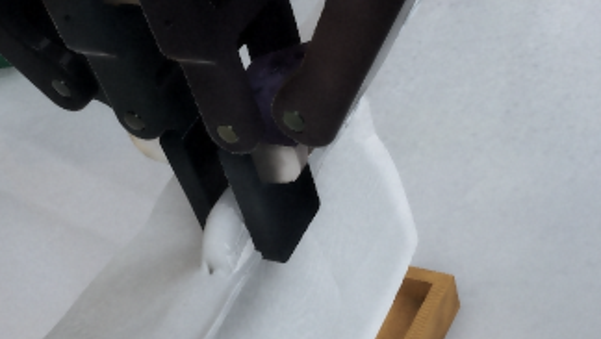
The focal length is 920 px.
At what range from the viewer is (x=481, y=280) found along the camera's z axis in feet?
1.61

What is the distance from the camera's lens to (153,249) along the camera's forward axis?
0.790 feet

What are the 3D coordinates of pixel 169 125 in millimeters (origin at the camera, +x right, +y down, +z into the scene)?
(-29, -10, 207)

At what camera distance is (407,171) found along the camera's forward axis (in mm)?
571

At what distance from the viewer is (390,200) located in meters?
0.37

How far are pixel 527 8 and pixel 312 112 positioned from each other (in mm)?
535

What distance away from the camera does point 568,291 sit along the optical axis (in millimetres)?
470

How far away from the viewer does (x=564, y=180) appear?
530mm

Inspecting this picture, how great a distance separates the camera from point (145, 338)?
8.22 inches

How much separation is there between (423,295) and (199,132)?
0.946 ft

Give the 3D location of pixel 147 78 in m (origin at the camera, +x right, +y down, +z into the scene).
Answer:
(-0.032, -0.019, 0.195)

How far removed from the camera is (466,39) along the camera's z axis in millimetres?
661

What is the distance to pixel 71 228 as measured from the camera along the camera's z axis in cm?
61.4

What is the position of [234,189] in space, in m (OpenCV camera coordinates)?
(-0.015, 0.005, 0.206)

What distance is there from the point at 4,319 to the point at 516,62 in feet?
1.23
